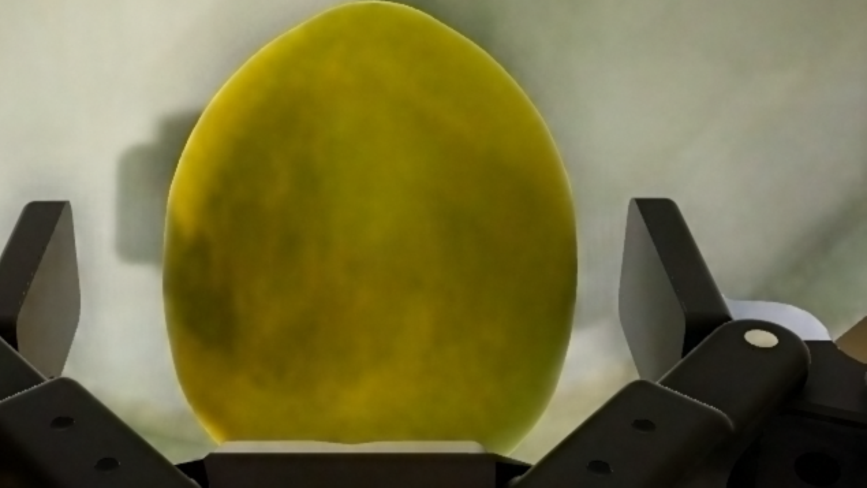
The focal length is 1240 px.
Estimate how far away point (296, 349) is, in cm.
16.0
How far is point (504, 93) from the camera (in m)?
0.170
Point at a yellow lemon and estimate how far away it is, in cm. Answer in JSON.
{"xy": [363, 182], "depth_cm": 15.7}
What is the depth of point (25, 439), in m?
0.126
